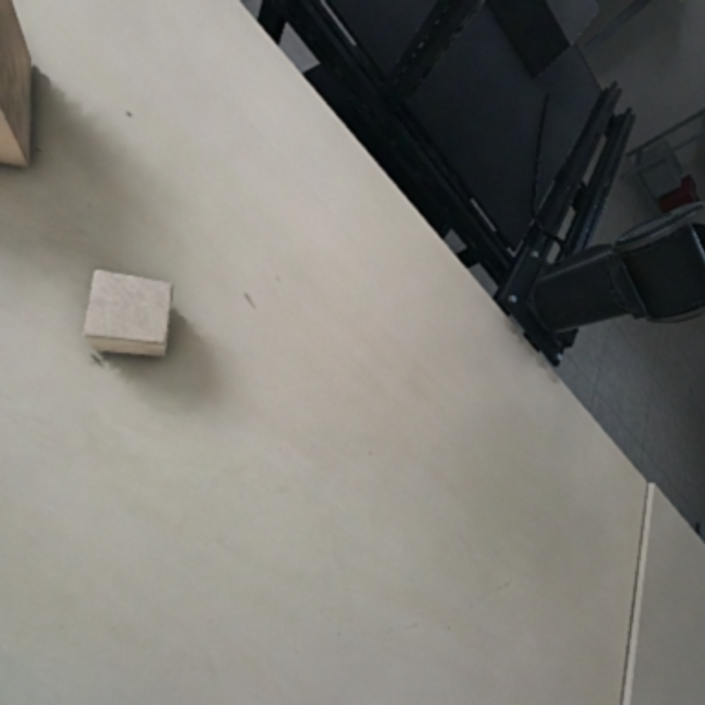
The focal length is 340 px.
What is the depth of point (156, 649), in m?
0.205
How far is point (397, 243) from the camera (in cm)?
36.8
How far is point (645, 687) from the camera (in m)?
0.439
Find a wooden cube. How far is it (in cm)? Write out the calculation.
Position in the image: (145, 305)
Endpoints: (122, 352), (135, 277)
Size in pixels = √((135 − 122)² + (352 − 277)²) = 76 px
Real size ≈ 4.7 cm
Depth = focal length × real size ÷ size in pixels = 340 × 4.7 ÷ 76 = 21.0 cm
